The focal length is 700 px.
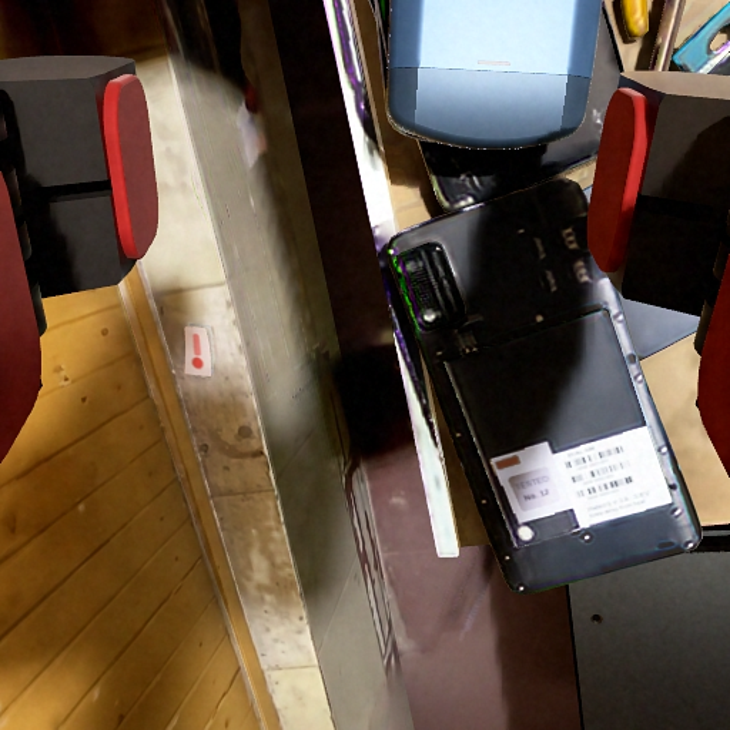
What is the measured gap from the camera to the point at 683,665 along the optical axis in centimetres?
59.1

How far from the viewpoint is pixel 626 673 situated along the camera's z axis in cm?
60.5

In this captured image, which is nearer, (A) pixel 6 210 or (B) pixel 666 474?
(A) pixel 6 210

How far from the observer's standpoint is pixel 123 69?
0.141 metres

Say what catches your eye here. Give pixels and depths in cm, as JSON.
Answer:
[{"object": "opened black phone", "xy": [522, 389], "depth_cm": 24.6}, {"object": "small white rectangle", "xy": [197, 360], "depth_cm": 66.6}, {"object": "opened black smartphone", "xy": [523, 245], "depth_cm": 23.5}, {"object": "blue phone", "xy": [496, 97], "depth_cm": 19.7}]

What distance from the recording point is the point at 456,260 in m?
0.239

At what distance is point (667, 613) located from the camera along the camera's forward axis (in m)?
0.582

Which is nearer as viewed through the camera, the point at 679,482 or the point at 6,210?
the point at 6,210

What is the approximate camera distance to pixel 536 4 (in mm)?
191

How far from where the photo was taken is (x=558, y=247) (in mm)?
233

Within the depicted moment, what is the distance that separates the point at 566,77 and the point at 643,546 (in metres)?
0.164

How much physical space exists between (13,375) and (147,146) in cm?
8.1

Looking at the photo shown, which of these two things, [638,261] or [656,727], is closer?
[638,261]

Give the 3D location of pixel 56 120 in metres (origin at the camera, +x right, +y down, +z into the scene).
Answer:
(-0.053, -0.042, 0.120)

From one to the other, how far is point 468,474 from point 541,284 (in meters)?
0.074

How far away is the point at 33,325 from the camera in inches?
3.68

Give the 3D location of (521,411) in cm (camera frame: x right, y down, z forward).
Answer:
(5.5, 1.6, 24.8)

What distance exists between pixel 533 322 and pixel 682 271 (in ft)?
0.366
